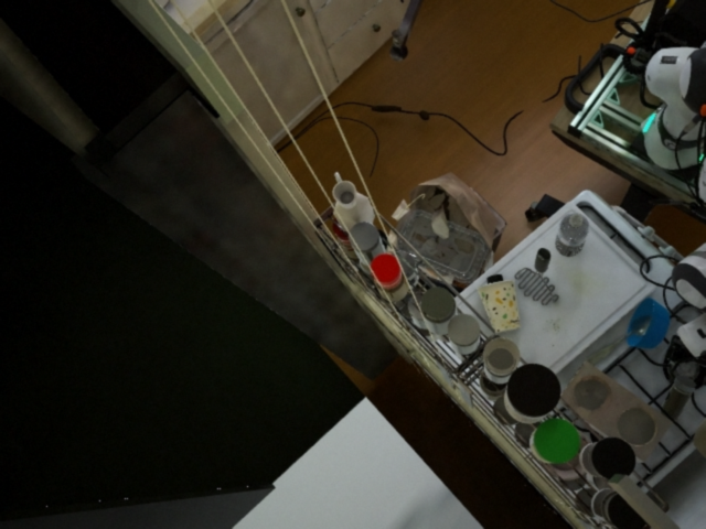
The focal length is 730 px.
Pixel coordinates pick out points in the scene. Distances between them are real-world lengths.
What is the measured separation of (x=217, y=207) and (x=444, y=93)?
2.138 metres

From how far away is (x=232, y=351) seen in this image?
9.529 ft

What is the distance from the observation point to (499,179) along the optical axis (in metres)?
2.840

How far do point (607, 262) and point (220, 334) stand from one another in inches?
66.00

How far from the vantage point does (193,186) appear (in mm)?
929

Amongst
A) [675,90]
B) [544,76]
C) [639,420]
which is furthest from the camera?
[544,76]

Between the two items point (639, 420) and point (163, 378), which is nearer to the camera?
point (639, 420)

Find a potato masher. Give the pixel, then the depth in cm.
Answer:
(542, 268), 152.2 cm

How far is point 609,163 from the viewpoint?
196.4cm

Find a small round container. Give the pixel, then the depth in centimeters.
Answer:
(495, 354), 91.8 centimeters

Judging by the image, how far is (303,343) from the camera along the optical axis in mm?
2863

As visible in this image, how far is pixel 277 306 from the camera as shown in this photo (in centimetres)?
145.4

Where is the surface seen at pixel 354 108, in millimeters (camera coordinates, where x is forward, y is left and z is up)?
(3030, -7, 646)

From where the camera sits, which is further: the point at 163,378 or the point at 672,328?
the point at 163,378

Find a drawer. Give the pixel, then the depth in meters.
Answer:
(331, 14), 2.655 meters

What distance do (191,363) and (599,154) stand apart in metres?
1.765

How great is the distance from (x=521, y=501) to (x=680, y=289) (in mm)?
1340

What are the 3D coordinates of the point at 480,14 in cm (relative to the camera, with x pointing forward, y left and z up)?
(304.4, -53.0, 103.9)

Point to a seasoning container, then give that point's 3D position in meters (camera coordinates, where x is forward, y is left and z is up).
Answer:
[536, 388], at (0.878, -0.220, -0.149)

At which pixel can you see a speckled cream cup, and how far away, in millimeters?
(507, 316), 1678 millimeters

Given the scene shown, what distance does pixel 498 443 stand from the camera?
144.5 centimetres

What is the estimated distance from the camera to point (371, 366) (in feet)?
8.219
